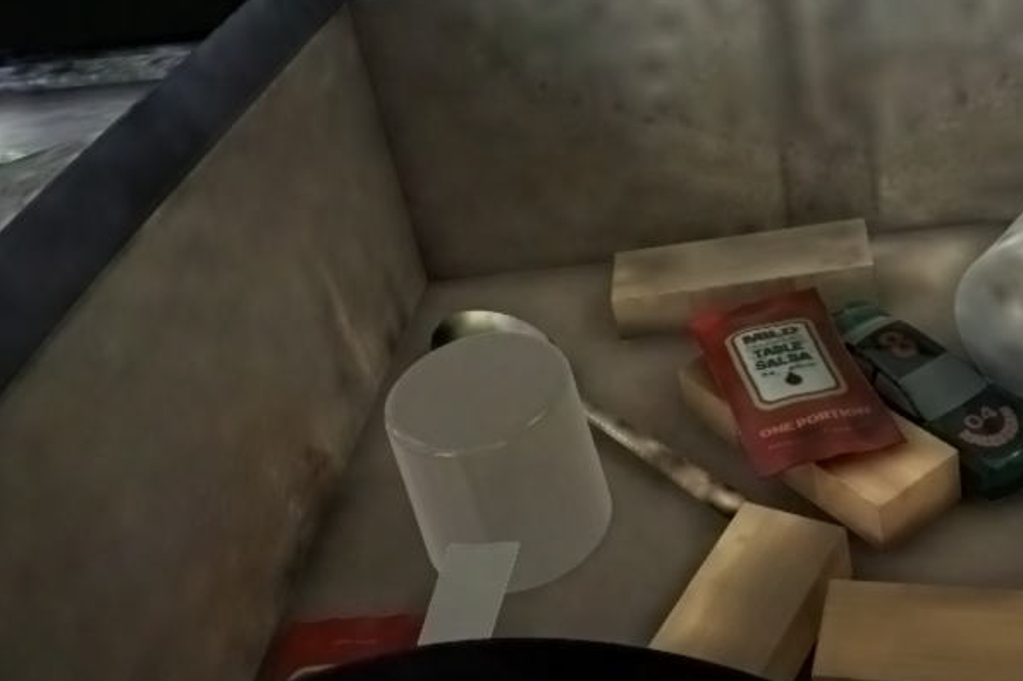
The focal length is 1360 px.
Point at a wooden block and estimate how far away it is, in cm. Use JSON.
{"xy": [879, 652], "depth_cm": 26.4}
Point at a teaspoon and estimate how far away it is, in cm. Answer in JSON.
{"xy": [700, 484], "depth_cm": 32.9}
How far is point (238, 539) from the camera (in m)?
0.310
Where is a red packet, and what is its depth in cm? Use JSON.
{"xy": [822, 401], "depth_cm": 32.0}
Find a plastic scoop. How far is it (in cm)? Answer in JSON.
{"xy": [516, 528], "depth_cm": 30.6}
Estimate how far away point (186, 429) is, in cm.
29.9
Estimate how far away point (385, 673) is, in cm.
22.3
